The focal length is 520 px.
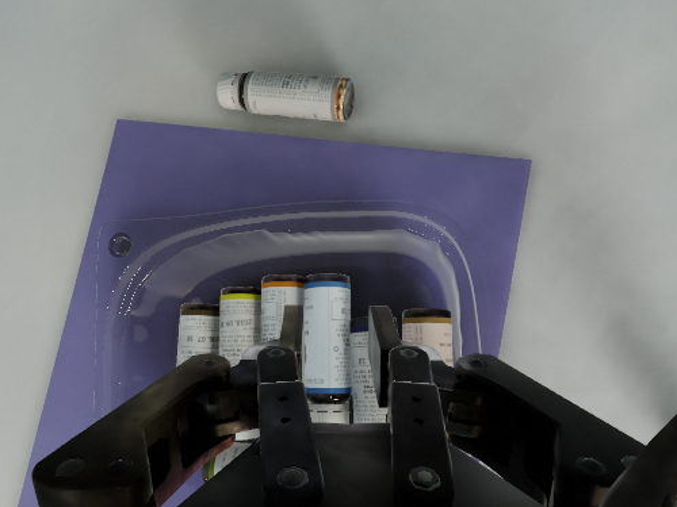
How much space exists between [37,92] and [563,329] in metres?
0.37

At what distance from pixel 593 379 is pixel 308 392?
13.6cm

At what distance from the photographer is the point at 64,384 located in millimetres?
311

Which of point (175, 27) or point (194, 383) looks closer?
point (194, 383)

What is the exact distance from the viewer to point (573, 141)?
0.27 metres

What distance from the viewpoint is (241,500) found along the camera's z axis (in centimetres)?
10.0

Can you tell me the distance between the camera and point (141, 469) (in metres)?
0.10

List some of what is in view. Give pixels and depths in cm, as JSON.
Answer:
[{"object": "small white oil bottle", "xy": [264, 99], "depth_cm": 29.5}]

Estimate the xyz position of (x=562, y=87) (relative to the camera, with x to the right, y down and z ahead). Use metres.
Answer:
(0.116, -0.086, 0.280)

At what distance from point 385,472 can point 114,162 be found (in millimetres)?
295

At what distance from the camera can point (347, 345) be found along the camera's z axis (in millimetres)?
257

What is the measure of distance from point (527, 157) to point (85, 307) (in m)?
0.27

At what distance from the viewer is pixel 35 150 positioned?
35.5cm

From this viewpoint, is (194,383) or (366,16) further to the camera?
(366,16)

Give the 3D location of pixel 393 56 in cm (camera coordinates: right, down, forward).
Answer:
(3.1, -11.3, 30.6)

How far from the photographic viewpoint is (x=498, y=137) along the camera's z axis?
28.2 cm

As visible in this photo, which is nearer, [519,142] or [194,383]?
[194,383]

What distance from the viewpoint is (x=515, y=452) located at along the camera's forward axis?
13.4 centimetres
